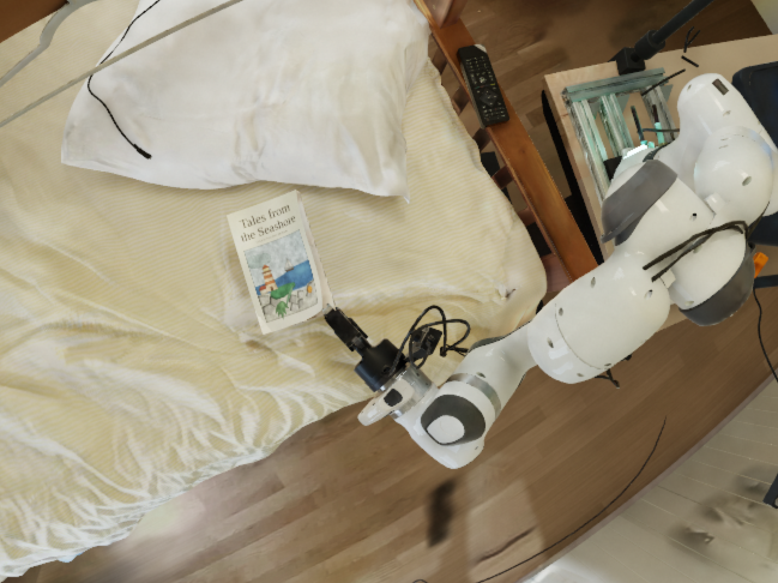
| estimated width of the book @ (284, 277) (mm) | 125 |
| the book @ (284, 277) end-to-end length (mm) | 200 |
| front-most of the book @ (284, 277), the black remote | book |
